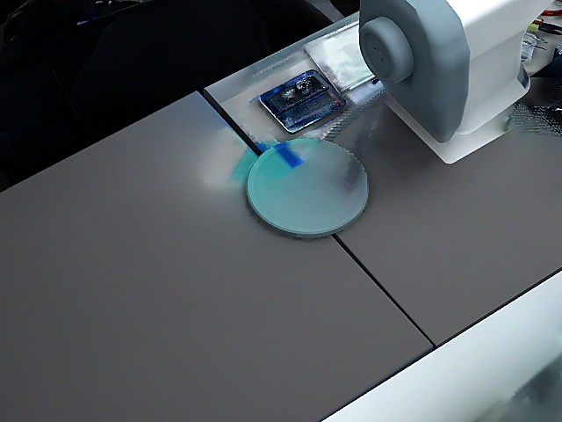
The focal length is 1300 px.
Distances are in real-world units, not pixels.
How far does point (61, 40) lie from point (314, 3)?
0.55 metres

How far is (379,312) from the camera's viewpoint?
1.50 metres

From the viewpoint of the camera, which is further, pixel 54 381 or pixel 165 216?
pixel 165 216

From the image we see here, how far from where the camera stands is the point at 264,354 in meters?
1.47

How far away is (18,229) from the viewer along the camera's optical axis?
5.189ft

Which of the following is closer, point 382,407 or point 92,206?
point 382,407

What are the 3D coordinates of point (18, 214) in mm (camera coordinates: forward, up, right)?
(1597, -4, -322)

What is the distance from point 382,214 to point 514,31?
0.897 ft

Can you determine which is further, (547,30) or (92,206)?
(547,30)

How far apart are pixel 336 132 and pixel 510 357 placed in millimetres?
382

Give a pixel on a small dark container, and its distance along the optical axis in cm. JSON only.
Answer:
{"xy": [276, 100], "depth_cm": 170.5}

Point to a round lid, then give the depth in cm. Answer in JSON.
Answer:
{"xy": [327, 183], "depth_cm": 161.0}

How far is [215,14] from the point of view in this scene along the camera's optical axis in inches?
84.17

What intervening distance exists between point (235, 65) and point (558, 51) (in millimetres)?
563

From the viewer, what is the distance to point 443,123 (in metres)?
1.57

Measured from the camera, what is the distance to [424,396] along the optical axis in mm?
1446

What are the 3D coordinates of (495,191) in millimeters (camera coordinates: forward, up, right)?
(1612, 24, 266)

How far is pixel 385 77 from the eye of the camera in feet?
5.06

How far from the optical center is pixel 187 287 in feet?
5.01
